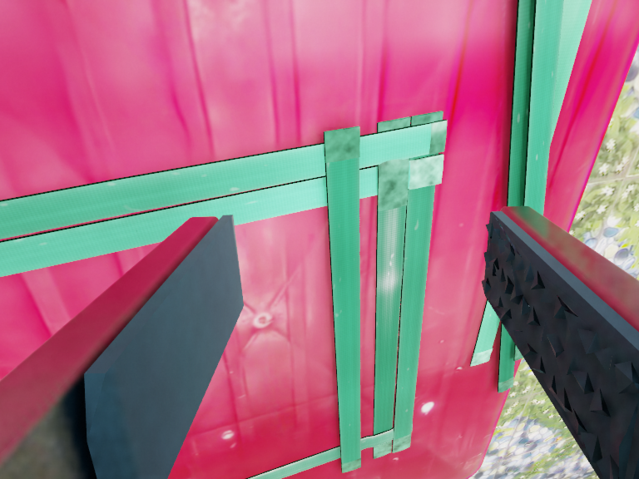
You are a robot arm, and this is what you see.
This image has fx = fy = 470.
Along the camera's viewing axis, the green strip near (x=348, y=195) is 21cm out.
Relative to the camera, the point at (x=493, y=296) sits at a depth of 9cm.
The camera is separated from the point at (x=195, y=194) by 20cm.
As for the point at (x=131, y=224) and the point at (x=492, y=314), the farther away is the point at (x=492, y=314).
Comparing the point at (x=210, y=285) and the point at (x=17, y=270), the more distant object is the point at (x=17, y=270).
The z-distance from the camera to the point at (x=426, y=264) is 26cm.
